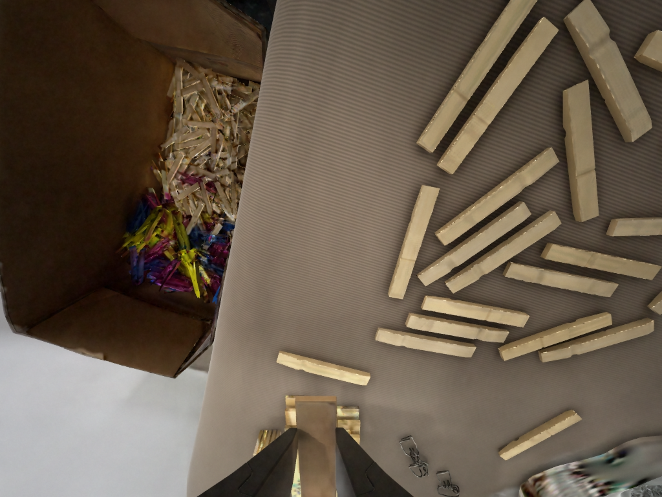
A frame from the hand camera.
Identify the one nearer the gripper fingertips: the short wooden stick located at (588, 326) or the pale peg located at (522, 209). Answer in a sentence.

Comparing distances from the fingertips to the short wooden stick located at (588, 326) and to the pale peg located at (522, 209), the shorter one belongs to the pale peg.

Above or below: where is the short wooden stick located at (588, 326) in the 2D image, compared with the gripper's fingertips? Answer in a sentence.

The short wooden stick located at (588, 326) appears above the gripper's fingertips in the 2D image.

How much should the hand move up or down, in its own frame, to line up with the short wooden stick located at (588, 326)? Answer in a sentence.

For the arm to point straight at the short wooden stick located at (588, 326), its up/down shift in the end effector's frame is 1.5 inches up.

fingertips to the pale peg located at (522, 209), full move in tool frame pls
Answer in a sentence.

The hand-frame displacement from the fingertips to the pale peg located at (522, 209) is 4.6 inches right, 4.5 inches up and 0.8 inches forward.

